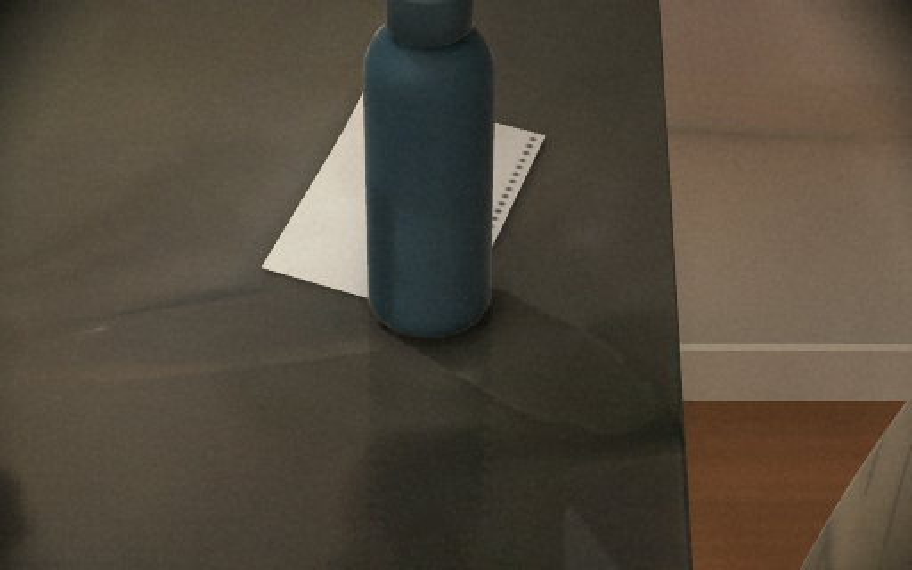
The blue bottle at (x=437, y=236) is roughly 68mm across.
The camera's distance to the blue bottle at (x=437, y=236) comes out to 1188mm.
